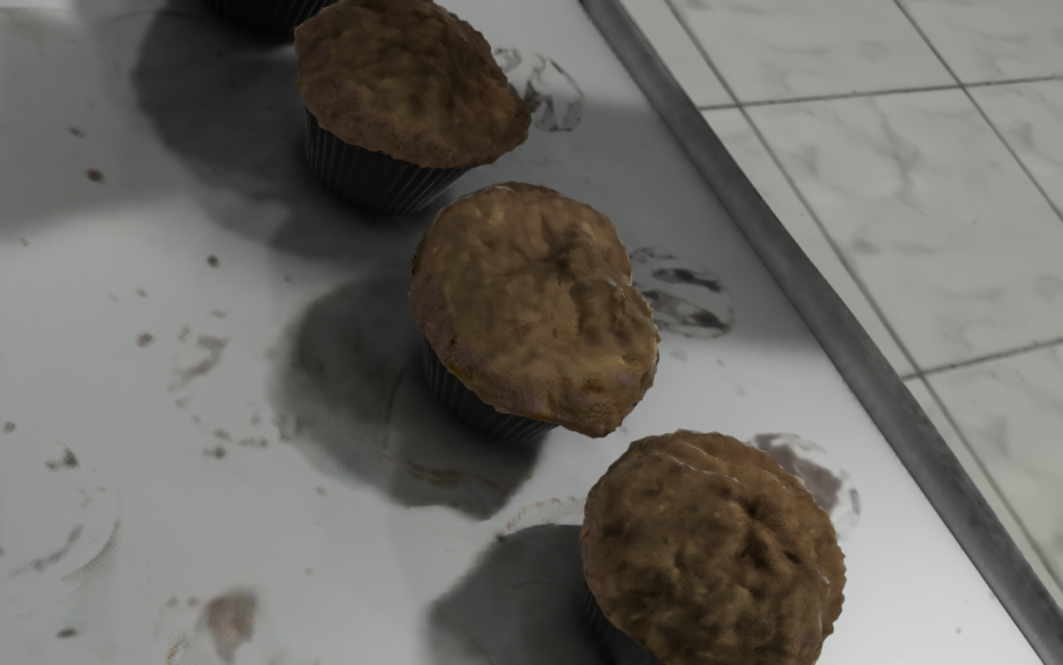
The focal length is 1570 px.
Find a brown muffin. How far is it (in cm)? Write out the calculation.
Position in the image: (459, 112)
Endpoints: (334, 3), (450, 184)
Apparent size = √((450 − 334)² + (184 − 3)²) = 215 px
Real size ≈ 6.9 cm
Depth = focal length × real size / apparent size = 1570 × 6.9 / 215 = 50.4 cm
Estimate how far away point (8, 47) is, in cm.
50.8
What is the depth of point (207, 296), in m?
0.477
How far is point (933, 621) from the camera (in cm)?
50.7
